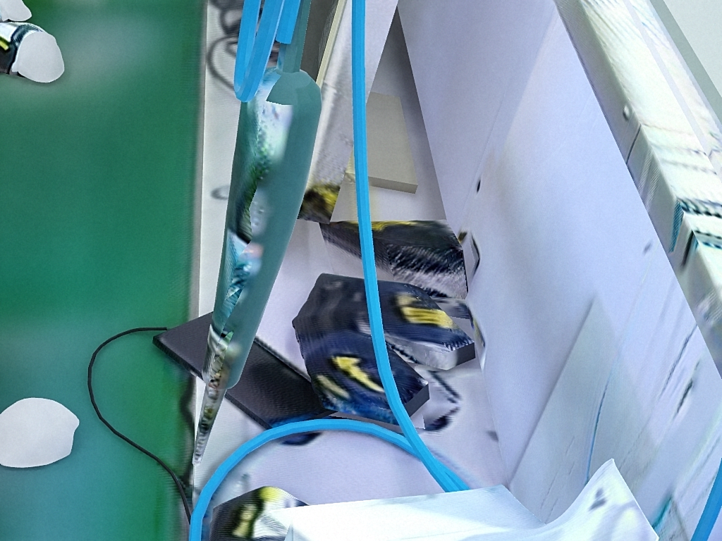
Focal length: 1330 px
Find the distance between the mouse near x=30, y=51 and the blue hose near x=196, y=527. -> 694 millimeters
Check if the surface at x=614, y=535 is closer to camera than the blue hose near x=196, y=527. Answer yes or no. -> yes
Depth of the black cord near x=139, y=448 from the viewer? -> 1072 millimeters
